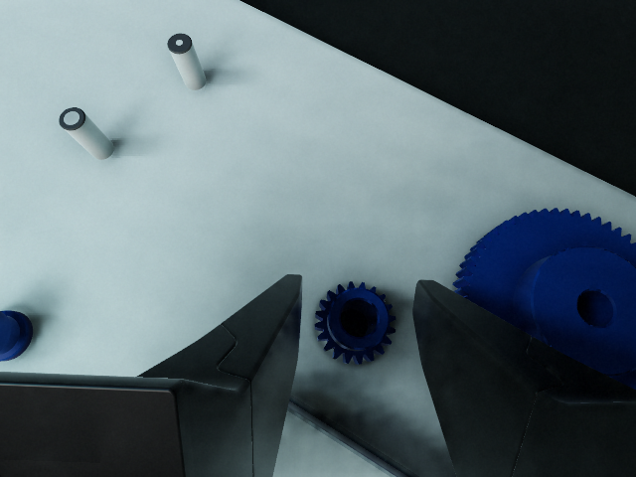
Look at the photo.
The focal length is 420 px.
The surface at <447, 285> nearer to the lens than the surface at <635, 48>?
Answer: Yes
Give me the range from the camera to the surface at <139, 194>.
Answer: Around 0.138 m
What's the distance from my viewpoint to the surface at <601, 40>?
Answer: Around 0.164 m
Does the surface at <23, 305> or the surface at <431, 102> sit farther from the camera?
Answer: The surface at <431, 102>
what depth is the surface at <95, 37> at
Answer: Around 0.155 m
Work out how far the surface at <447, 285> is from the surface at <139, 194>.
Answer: Around 0.102 m
